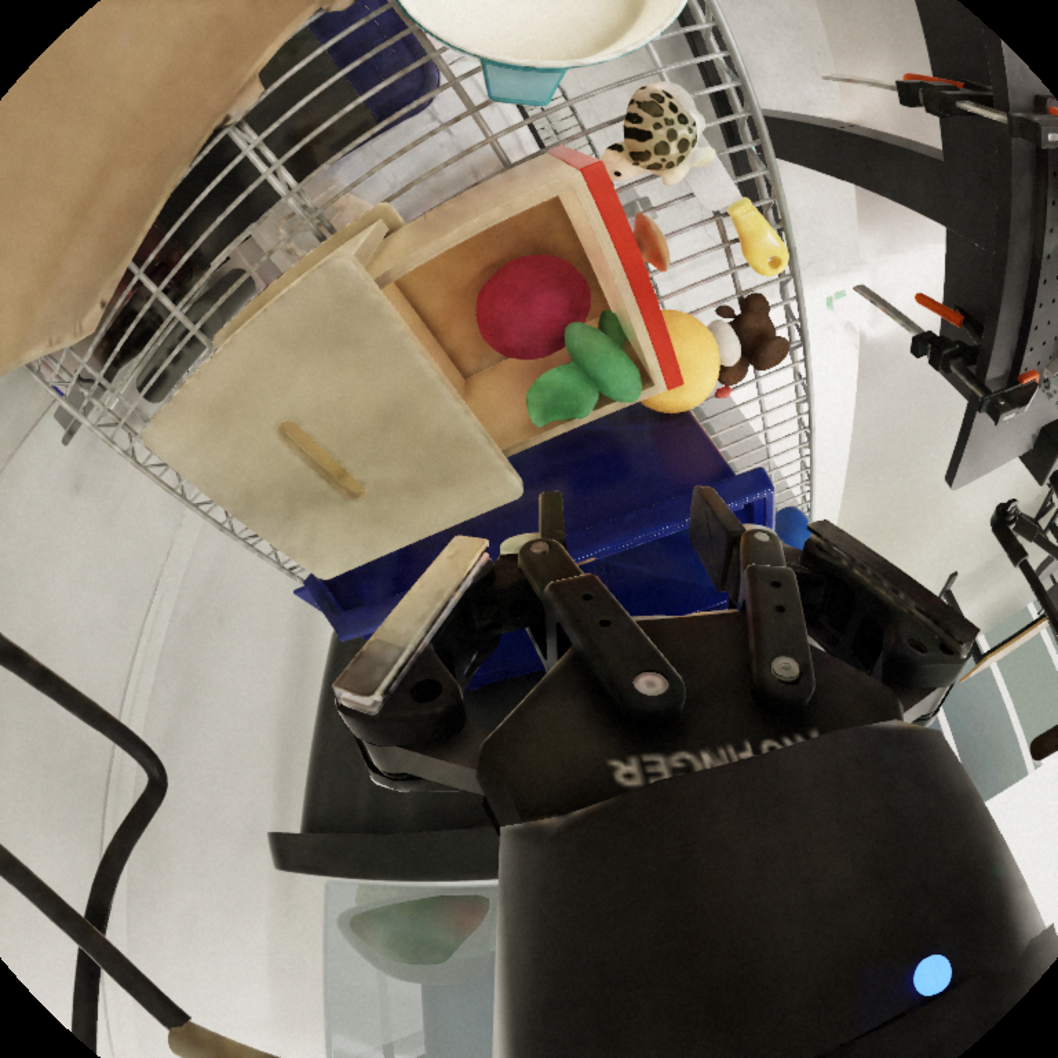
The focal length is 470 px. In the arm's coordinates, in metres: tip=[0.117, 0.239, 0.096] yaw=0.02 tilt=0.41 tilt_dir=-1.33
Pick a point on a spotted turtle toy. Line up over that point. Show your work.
Spotted turtle toy: pixel (659, 130)
Spot straight below the gripper: (560, 321)
Error right in the picture ≈ 0.050 m
Error up in the picture ≈ 0.120 m
Picture right, in the arm's axes = (cos(yaw), sin(yaw)) = (cos(0.02), sin(0.02)) = (1.000, 0.020)
Picture up, in the arm's axes = (-sin(yaw), cos(yaw)) = (-0.020, 1.000)
Move = error right × picture right + error up × picture up = 0.050 × (1.000, 0.020) + 0.120 × (-0.020, 1.000) = (0.048, 0.121) m
Target = tip + move = (0.117, 0.239) + (0.048, 0.121) = (0.165, 0.360) m
Distance to move = √(0.048² + 0.121²) = 0.130 m
Lined up before moving (within 0.02 m)? 0.130 ≥ 0.02, so no
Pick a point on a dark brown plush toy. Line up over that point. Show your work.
Dark brown plush toy: pixel (743, 350)
Spot straight below the gripper: (560, 321)
Error right in the picture ≈ 0.124 m
Error up in the picture ≈ -0.020 m
Picture right, in the arm's axes = (cos(yaw), sin(yaw)) = (cos(0.02), sin(0.02)) = (1.000, 0.020)
Picture up, in the arm's axes = (-sin(yaw), cos(yaw)) = (-0.020, 1.000)
Move = error right × picture right + error up × picture up = 0.124 × (1.000, 0.020) + (-0.020) × (-0.020, 1.000) = (0.124, -0.018) m
Target = tip + move = (0.117, 0.239) + (0.124, -0.018) = (0.241, 0.221) m
Distance to move = √(0.124² + (-0.018)²) = 0.125 m
Lined up before moving (within 0.02 m)? 0.125 ≥ 0.02, so no
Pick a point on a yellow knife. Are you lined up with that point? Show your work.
Yellow knife: pixel (748, 226)
Spot straight below the gripper: (560, 321)
Error right in the picture ≈ 0.117 m
Error up in the picture ≈ 0.065 m
Picture right, in the arm's axes = (cos(yaw), sin(yaw)) = (cos(0.02), sin(0.02)) = (1.000, 0.020)
Picture up, in the arm's axes = (-sin(yaw), cos(yaw)) = (-0.020, 1.000)
Move = error right × picture right + error up × picture up = 0.117 × (1.000, 0.020) + 0.065 × (-0.020, 1.000) = (0.116, 0.067) m
Target = tip + move = (0.117, 0.239) + (0.116, 0.067) = (0.233, 0.306) m
Distance to move = √(0.116² + 0.067²) = 0.134 m
Lined up (within 0.02 m)? 0.134 ≥ 0.02, so no
